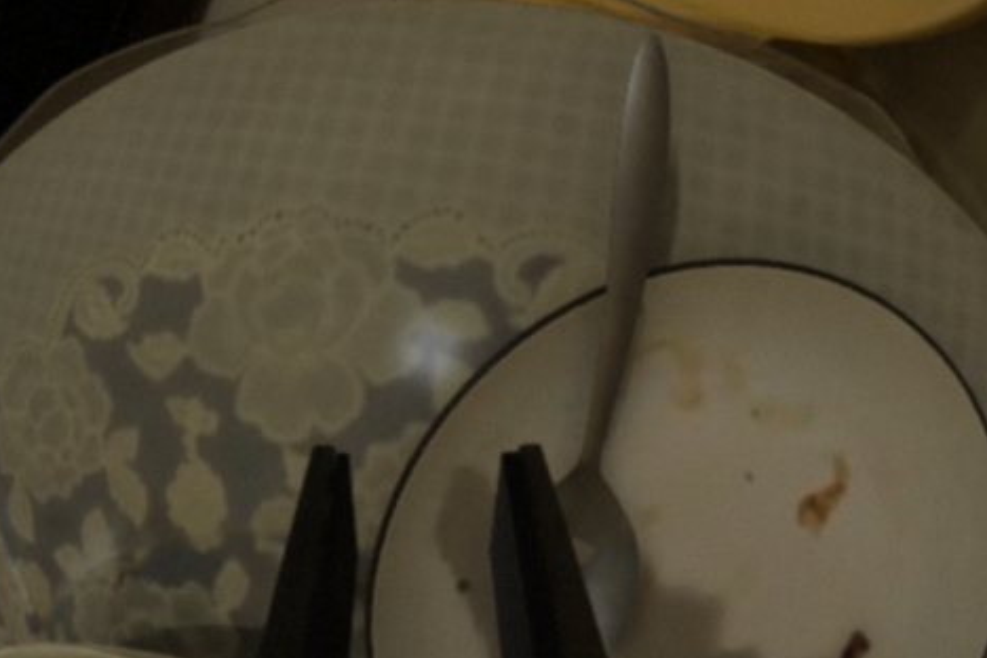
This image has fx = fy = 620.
[INFO] pre-approach end effector alignment for the steel spoon at <610, 570> (m; count left and up as positive): (-0.058, -0.065)
[INFO] the cream plate at <764, 448> lateral side relative to the gripper: right
[INFO] measured fingertip distance to the surface at <595, 355> (m): 0.083
[INFO] the steel spoon at <610, 570> forward offset from the fingertips along the gripper's axis (m): 0.030
[INFO] TCP approach distance the cream plate at <764, 448> (m): 0.045
